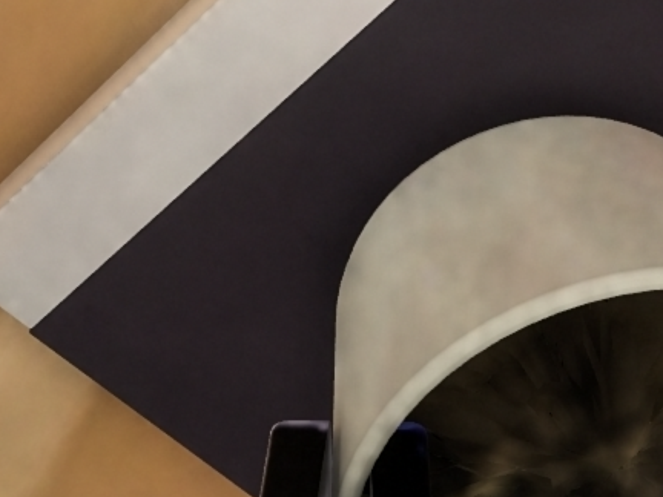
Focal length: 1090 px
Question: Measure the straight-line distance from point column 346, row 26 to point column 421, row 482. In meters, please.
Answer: Around 0.076 m.

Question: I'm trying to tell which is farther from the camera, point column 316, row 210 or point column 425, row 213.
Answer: Point column 316, row 210.

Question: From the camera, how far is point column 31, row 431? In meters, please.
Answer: Around 0.239 m.

